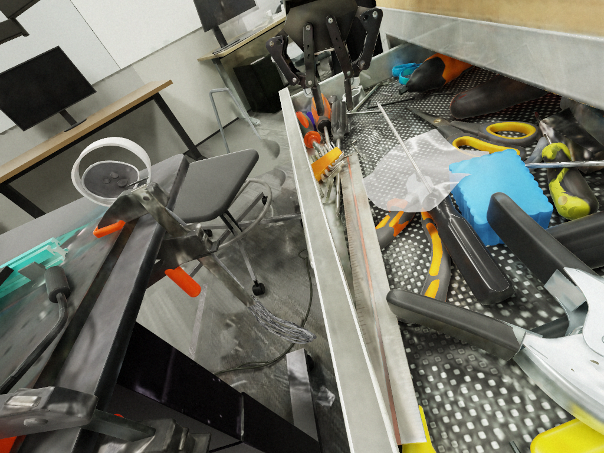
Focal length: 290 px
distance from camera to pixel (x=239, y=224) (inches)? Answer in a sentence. It's about 57.1 in away.
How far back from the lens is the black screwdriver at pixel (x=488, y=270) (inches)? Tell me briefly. 7.0 in from the camera.
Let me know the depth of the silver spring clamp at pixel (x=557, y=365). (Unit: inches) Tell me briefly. Approximately 4.8 in.
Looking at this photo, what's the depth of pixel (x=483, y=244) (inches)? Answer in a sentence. That's 7.4 in.
